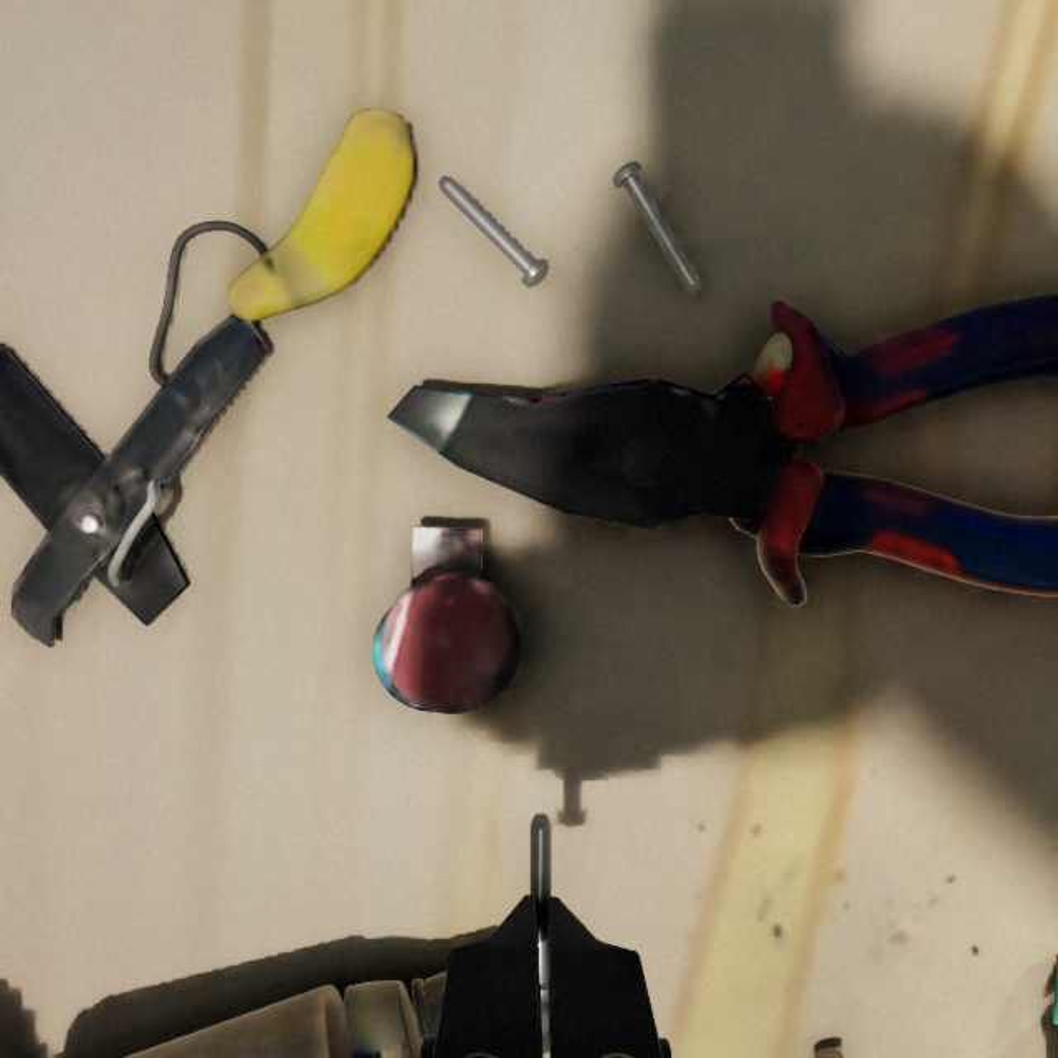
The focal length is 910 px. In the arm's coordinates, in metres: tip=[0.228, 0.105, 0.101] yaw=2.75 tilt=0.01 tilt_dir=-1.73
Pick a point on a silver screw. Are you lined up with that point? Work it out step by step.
Silver screw: pixel (675, 257)
Going straight down, the gripper lands at: (538, 816)
Gap right in the image ≈ 0.031 m
Gap up in the image ≈ 0.127 m
Image right, in the arm's axes = (cos(yaw), sin(yaw)) = (cos(2.75), sin(2.75)) = (-0.924, 0.382)
Image up, in the arm's axes = (-sin(yaw), cos(yaw)) = (-0.382, -0.924)
Move = gap right × image right + gap up × image up = 0.031 × (-0.924, 0.382) + 0.127 × (-0.382, -0.924) = (-0.077, -0.106) m
New position = tip + move = (0.228, 0.105) + (-0.077, -0.106) = (0.151, -0.001) m
Length of the move = √((-0.077)² + (-0.106)²) = 0.131 m
Lined up (within 0.02 m)? 0.131 ≥ 0.02, so no
